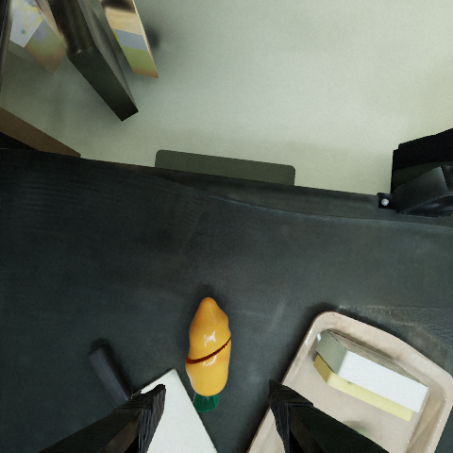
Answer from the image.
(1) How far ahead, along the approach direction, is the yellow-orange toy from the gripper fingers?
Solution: Roughly 34 millimetres.
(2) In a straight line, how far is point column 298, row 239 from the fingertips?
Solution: Roughly 136 millimetres.
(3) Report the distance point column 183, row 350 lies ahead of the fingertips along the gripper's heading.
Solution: Roughly 67 millimetres.
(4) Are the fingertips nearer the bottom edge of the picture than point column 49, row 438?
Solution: Nope.
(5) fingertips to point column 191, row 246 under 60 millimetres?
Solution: Nope.
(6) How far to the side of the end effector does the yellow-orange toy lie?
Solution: 11 millimetres to the left.
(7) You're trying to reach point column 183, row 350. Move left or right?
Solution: Left.
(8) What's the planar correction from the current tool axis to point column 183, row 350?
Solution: 34 millimetres to the left; 19 millimetres down.
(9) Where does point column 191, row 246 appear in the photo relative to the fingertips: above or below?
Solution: Above.
